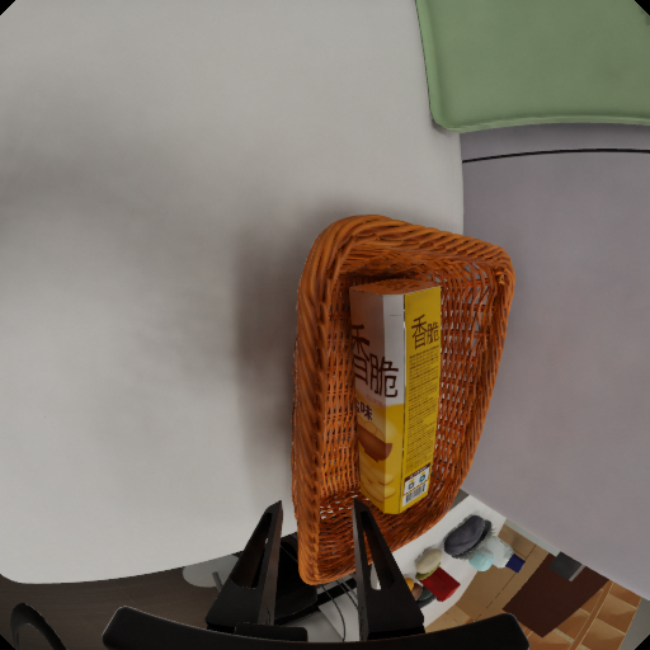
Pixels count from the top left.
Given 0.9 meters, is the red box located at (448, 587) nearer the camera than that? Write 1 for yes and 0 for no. 1
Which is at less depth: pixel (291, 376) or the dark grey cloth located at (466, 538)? pixel (291, 376)
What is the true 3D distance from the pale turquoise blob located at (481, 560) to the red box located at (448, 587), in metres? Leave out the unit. 0.293
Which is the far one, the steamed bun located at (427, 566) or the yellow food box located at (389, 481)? steamed bun
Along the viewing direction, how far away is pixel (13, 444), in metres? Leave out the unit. 0.135
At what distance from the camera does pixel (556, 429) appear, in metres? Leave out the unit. 0.241
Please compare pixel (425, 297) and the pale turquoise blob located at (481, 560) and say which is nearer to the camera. pixel (425, 297)
